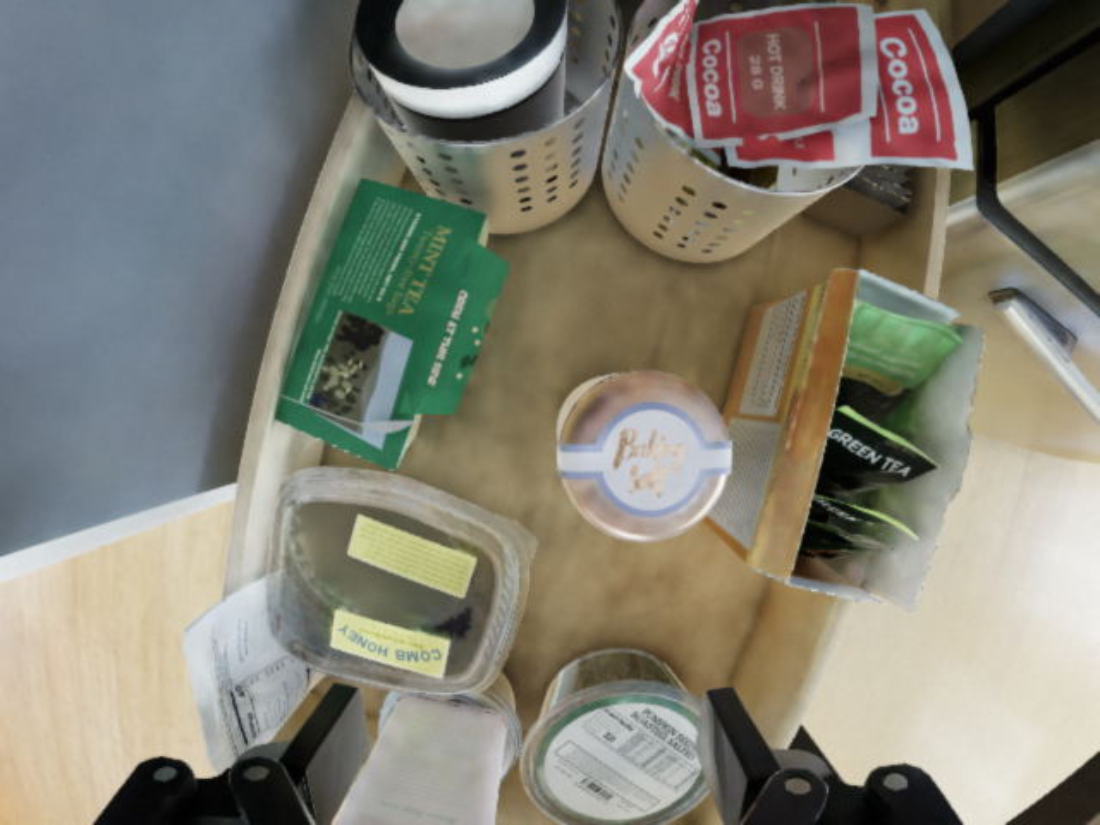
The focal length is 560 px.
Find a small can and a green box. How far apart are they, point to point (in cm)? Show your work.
Small can: at (638, 470), depth ≈ 19.9 cm
Green box: at (401, 365), depth ≈ 24.9 cm
Gap across the image ≈ 10.8 cm
Depth gap = 24.9 - 19.9 = 5.0 cm
Distance = √(gap across the image² + depth gap²) = √(10.8² + 5.0²) = 11.9 cm
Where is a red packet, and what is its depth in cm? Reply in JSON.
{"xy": [751, 83], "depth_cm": 20.4}
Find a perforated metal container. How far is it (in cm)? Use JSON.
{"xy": [648, 158], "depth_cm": 22.7}
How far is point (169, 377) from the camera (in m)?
0.211
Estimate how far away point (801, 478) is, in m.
0.210
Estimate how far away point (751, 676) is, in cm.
32.0
